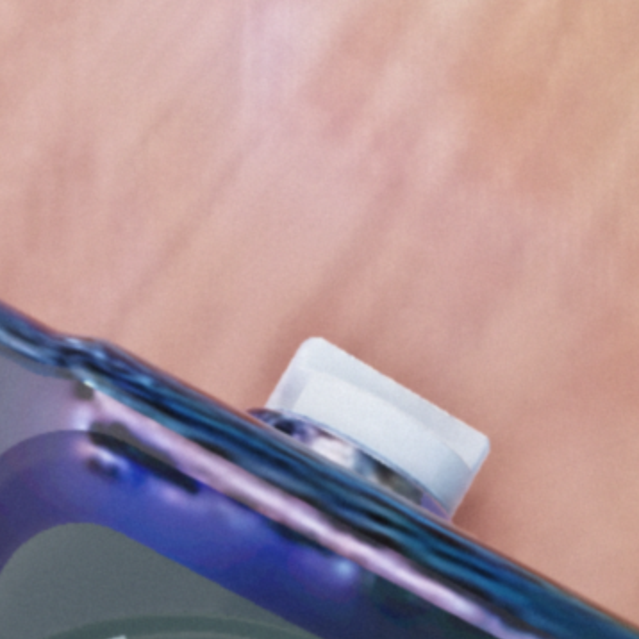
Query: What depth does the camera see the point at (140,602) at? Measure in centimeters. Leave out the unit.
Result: 51.9
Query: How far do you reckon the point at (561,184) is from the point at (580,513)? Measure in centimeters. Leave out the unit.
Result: 4.7
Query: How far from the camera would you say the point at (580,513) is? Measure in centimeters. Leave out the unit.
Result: 56.3
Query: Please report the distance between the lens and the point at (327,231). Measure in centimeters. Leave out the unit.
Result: 57.4
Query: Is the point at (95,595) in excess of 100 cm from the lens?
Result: Nope
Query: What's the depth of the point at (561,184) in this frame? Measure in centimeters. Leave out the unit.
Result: 57.6
